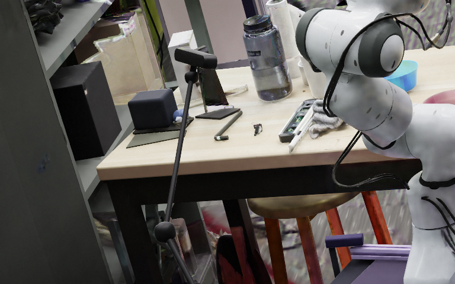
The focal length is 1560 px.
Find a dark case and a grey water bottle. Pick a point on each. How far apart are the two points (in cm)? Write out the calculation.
Dark case: pixel (157, 114), depth ≈ 388.8 cm
Grey water bottle: pixel (265, 78), depth ≈ 386.6 cm
Difference in the image plane ≈ 28.4 cm
Depth difference = 388.8 − 386.6 = 2.2 cm
Distance = √(difference in the image plane² + depth difference²) = √(28.4² + 2.2²) = 28.5 cm
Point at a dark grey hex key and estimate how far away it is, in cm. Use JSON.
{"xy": [222, 138], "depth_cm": 372.8}
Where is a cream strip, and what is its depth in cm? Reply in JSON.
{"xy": [239, 89], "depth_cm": 400.7}
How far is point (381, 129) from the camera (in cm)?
295.2
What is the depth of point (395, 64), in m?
2.819
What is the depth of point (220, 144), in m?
3.717
